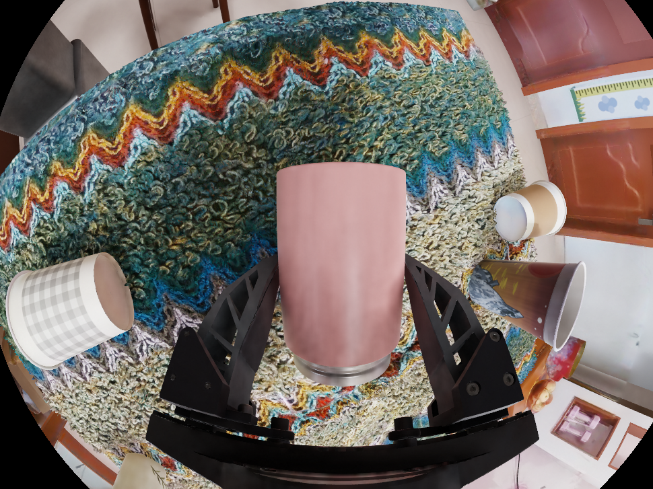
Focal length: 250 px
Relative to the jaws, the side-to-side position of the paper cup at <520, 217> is 20 centimetres to the right.
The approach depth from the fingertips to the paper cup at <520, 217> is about 9 centimetres.
